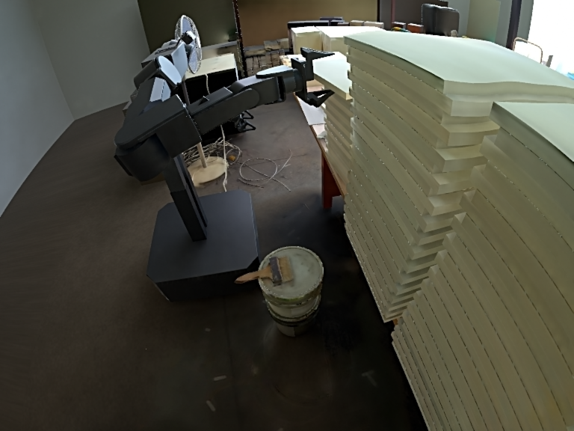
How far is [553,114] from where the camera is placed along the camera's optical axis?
0.17 metres

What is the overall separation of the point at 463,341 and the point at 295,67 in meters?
0.64

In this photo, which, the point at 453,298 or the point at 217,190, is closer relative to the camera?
the point at 453,298

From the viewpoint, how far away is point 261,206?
6.488 feet

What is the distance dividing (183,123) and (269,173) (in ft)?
5.66

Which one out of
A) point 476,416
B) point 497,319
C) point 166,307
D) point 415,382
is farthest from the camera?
point 166,307

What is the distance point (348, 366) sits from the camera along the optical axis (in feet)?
3.85

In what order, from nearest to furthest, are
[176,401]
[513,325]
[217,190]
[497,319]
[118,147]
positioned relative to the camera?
[513,325] < [497,319] < [118,147] < [176,401] < [217,190]

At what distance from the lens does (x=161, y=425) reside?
99.4cm

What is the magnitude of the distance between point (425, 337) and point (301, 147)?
2253 mm

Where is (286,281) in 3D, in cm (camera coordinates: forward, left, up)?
(100.8, 0.1, -23.8)

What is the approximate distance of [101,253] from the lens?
5.845ft

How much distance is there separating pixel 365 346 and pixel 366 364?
0.290ft

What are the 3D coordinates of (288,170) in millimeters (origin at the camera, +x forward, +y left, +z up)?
(2245, -15, 353)

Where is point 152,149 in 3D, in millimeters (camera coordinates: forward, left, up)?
(528, 274, 135)

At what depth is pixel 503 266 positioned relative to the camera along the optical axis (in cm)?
20.2

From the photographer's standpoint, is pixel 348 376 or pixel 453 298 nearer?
pixel 453 298

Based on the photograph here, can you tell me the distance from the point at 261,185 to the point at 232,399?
4.907 ft

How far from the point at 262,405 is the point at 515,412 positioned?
1158mm

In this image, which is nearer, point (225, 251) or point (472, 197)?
point (472, 197)

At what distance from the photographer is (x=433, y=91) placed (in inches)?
9.49

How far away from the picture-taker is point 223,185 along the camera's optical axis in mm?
2171

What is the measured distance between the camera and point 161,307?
146.1 cm
